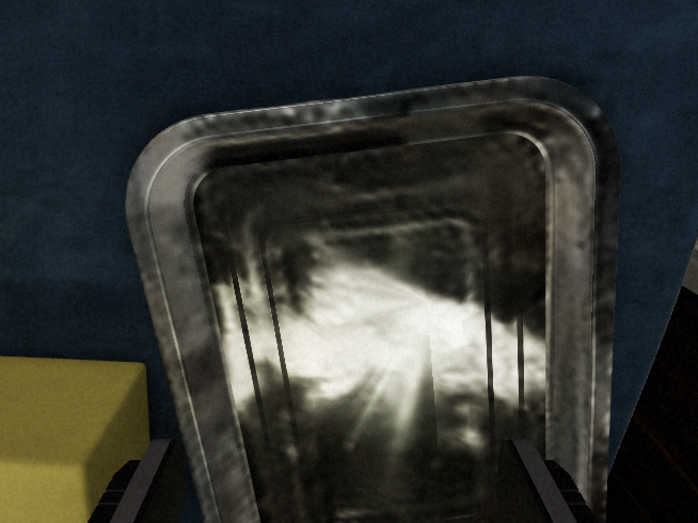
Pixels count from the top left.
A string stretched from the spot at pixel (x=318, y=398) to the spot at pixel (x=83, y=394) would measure 10 cm.
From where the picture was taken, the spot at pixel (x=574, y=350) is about 23 cm away.
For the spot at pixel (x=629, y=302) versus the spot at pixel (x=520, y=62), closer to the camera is the spot at pixel (x=520, y=62).
